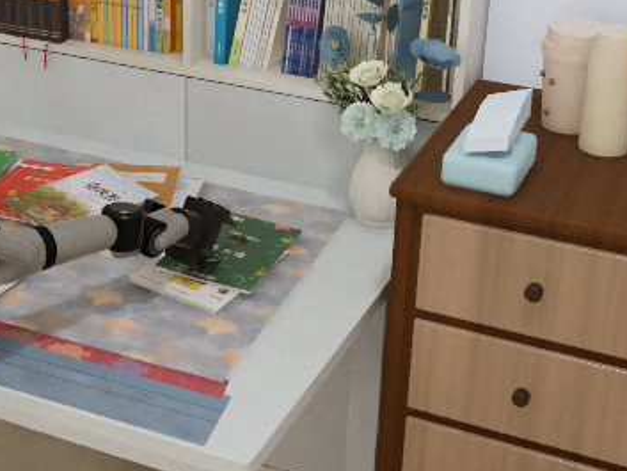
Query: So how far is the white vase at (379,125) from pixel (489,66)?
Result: 0.9 feet.
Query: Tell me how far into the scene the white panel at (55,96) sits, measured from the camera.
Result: 8.6 feet.
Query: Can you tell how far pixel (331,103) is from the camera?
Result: 7.8 feet.
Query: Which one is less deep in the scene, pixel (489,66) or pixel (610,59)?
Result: Pixel (610,59).
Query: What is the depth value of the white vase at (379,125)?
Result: 7.3 feet.
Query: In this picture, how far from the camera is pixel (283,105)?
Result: 8.0 feet.
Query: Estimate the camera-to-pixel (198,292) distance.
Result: 6.9 feet.
